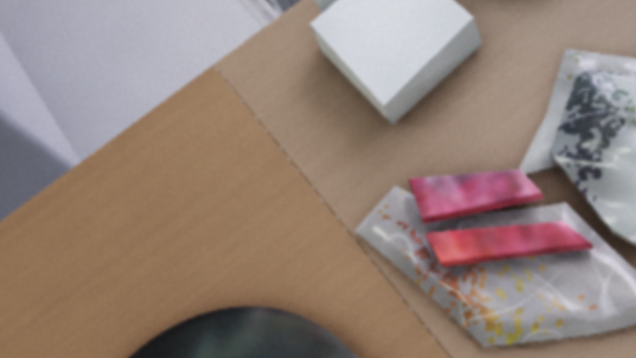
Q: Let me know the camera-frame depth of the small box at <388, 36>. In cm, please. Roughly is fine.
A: approx. 51 cm
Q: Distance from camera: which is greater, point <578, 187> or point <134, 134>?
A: point <134, 134>
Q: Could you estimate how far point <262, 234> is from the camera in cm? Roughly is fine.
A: approx. 51 cm
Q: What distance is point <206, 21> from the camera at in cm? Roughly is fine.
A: approx. 148 cm
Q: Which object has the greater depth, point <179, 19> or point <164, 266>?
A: point <179, 19>
